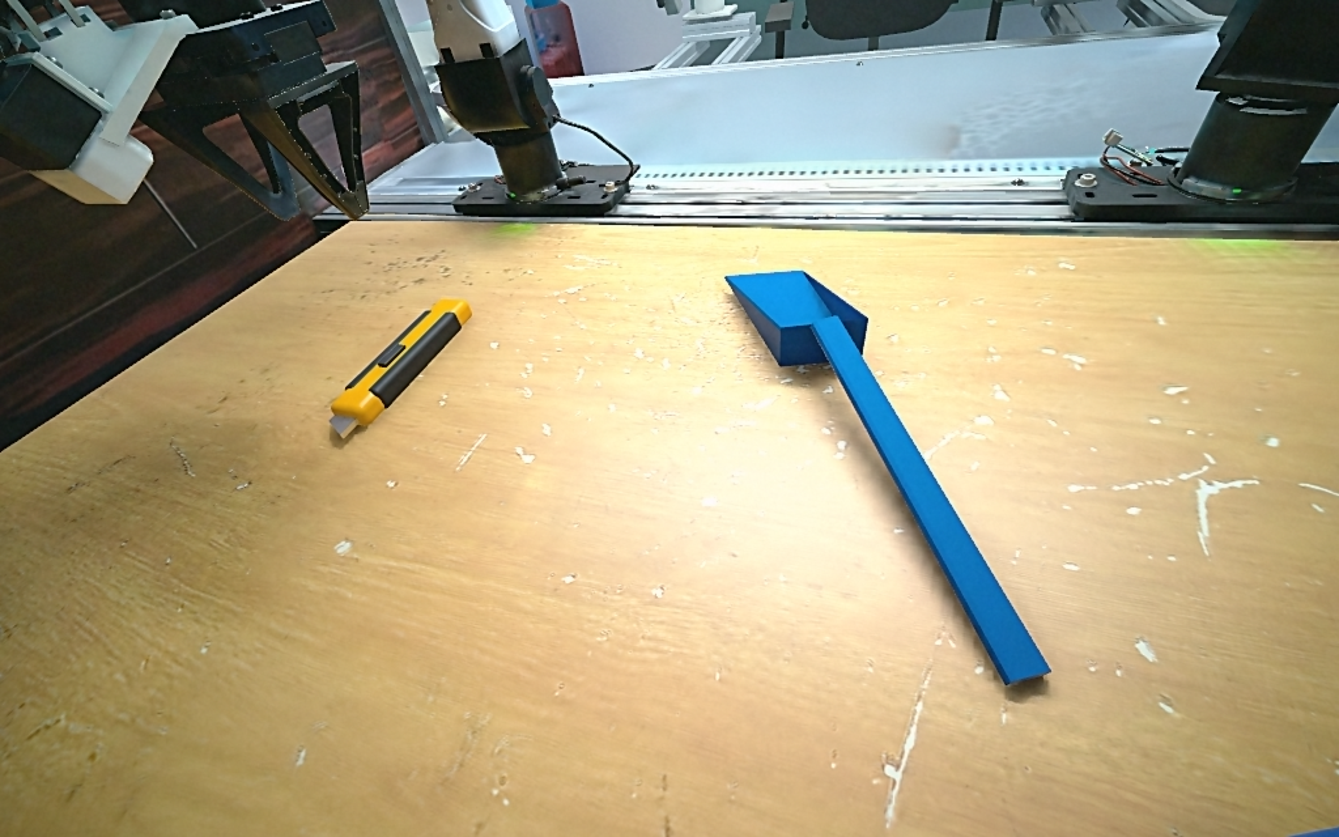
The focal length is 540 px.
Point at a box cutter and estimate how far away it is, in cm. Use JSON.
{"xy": [368, 383], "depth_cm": 38.9}
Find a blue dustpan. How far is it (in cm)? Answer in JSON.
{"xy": [793, 331], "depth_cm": 34.0}
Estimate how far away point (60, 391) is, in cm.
48.9
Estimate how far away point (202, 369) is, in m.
0.465
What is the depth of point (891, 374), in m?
0.344
